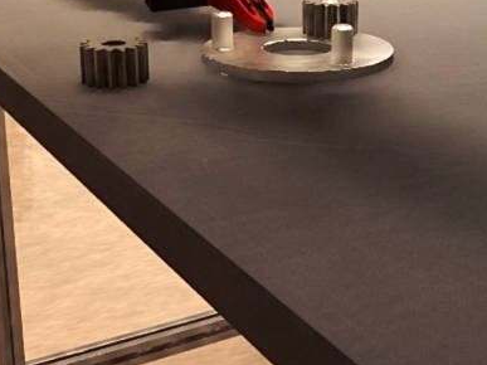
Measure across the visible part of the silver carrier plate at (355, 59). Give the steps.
Real size ≈ 13.3 cm
Edges: (206, 42), (392, 62)
Size in pixels = √((392 − 206)² + (62 − 42)²) = 187 px
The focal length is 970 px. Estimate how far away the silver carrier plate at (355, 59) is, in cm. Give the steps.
Depth = focal length × real size / size in pixels = 970 × 13.3 / 187 = 69.0 cm
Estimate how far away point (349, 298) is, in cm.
34.9
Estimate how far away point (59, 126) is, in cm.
55.1
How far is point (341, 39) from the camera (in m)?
0.64
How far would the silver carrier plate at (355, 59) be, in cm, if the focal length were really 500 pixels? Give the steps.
Depth = focal length × real size / size in pixels = 500 × 13.3 / 187 = 35.6 cm
